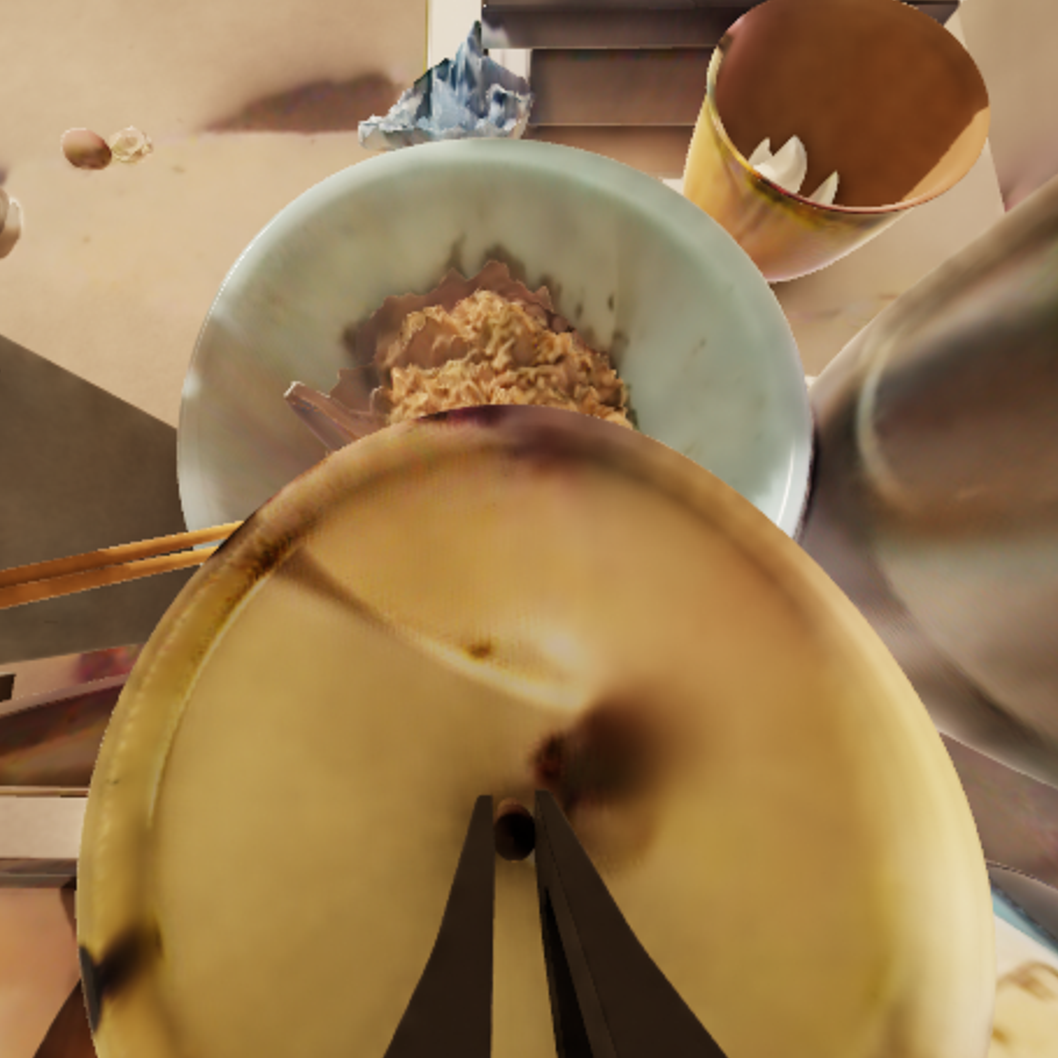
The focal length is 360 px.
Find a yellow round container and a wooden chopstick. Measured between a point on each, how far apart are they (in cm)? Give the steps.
Yellow round container: at (884, 54), depth ≈ 28.8 cm
Wooden chopstick: at (12, 596), depth ≈ 13.3 cm
Gap across the image ≈ 65.3 cm
Depth gap = 28.8 - 13.3 = 15.5 cm
Distance = sqrt(gap across the image^2 + depth gap^2) = sqrt(65.3^2 + 15.5^2) = 67.1 cm
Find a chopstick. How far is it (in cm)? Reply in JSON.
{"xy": [49, 573], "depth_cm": 14.3}
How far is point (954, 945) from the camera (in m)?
0.078
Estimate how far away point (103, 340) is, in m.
1.247
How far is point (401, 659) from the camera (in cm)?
9.4
